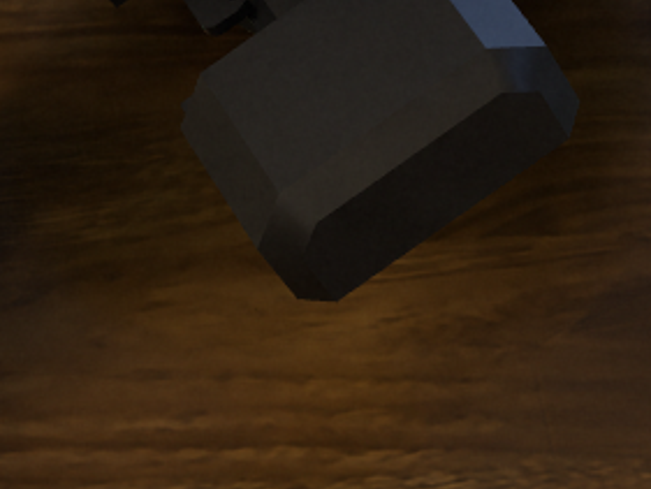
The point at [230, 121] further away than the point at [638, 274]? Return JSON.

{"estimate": false}

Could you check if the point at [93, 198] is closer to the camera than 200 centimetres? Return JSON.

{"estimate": true}

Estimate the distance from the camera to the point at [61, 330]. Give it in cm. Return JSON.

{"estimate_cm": 72.2}

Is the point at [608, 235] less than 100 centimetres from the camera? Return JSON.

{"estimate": true}

